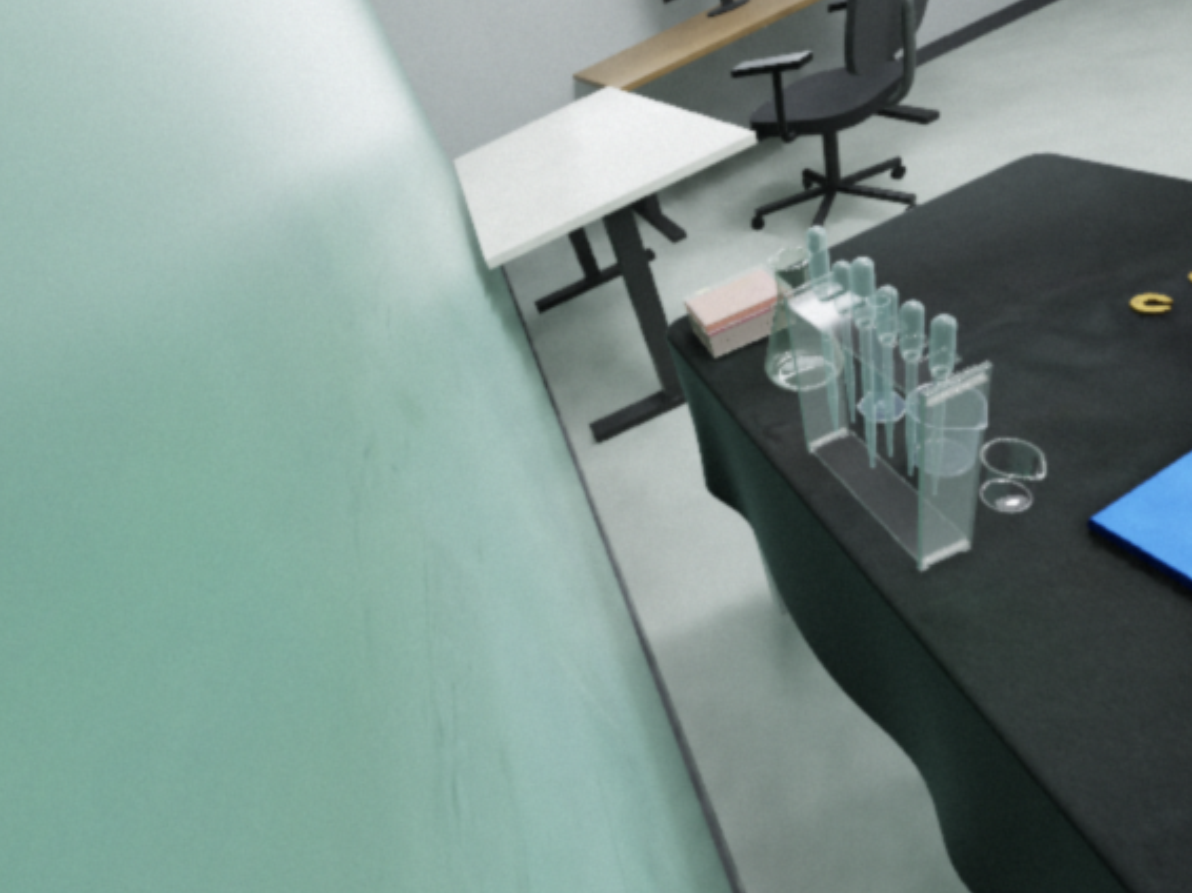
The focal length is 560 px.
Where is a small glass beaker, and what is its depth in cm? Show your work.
Position in the image: (999, 485)
Opposite edges: (1012, 438), (1012, 511)
Span in pixels = 511 - 438 = 73 px
True span: about 5.7 cm
Distance from the camera = focal length * true span / span in pixels = 560 * 5.7 / 73 = 43.7 cm
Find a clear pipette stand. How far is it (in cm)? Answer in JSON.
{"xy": [963, 409], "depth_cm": 33.4}
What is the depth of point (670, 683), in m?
1.17
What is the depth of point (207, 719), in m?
0.13
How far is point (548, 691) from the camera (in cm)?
40.3
